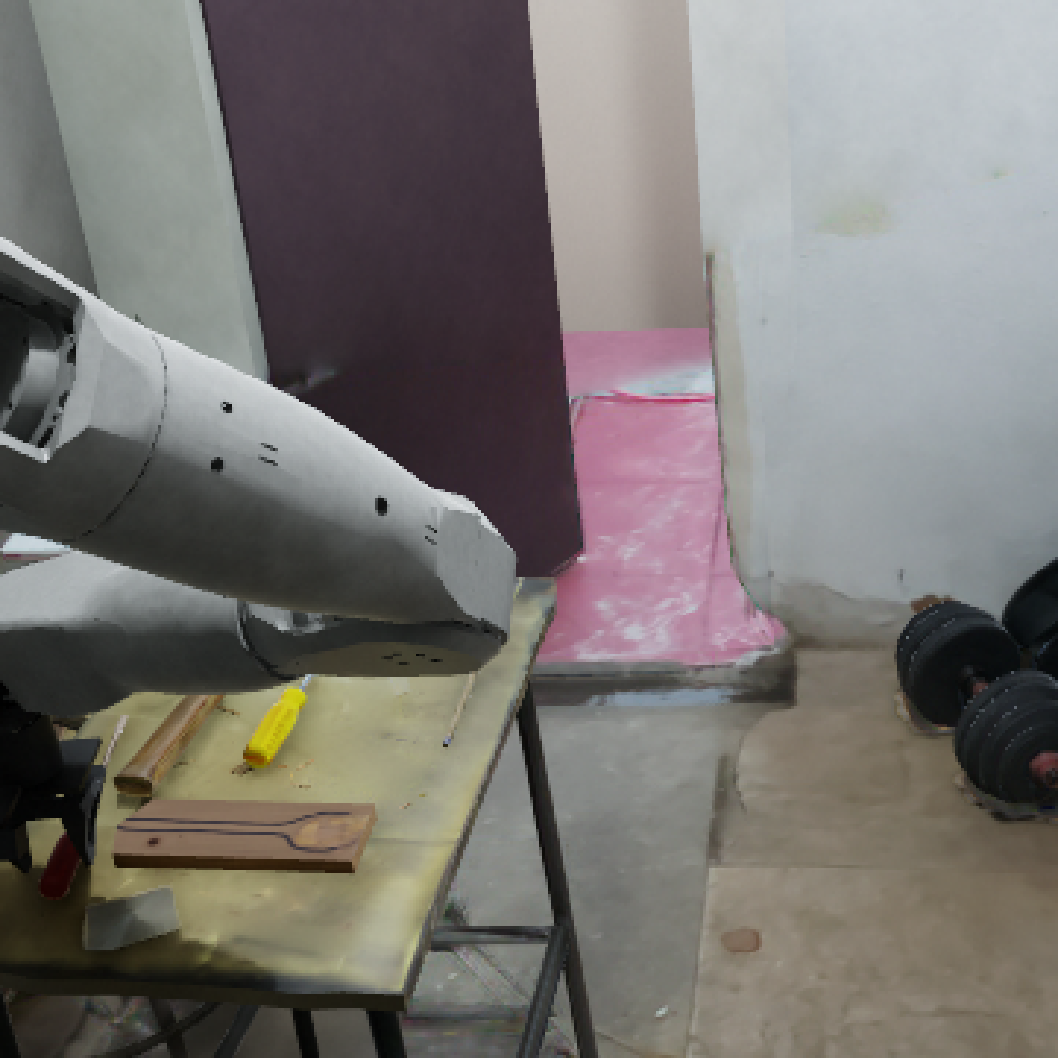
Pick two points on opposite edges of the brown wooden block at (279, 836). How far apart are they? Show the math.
Physical span ≈ 22.1 cm
Endpoints: (117, 832), (368, 839)
Span in the image = √((368 - 117)² + (839 - 832)²) = 251 px
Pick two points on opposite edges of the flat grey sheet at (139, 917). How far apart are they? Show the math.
Physical span ≈ 7.0 cm
Endpoints: (85, 931), (175, 908)
Span in the image = √((175 - 85)² + (931 - 908)²) = 93 px
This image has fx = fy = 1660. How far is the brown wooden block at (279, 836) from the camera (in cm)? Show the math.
Distance = focal length · physical span / span in the image = 1660 · 22.1 / 251 = 146.2 cm
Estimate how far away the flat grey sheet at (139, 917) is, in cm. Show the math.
Distance = focal length · physical span / span in the image = 1660 · 7.0 / 93 = 124.9 cm
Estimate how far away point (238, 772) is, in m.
1.50
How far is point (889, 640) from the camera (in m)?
2.84
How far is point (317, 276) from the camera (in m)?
2.83
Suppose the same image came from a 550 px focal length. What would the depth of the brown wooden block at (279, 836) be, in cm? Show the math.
Distance = focal length · physical span / span in the image = 550 · 22.1 / 251 = 48.4 cm
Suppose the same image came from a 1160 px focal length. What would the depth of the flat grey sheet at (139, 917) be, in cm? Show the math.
Distance = focal length · physical span / span in the image = 1160 · 7.0 / 93 = 87.3 cm
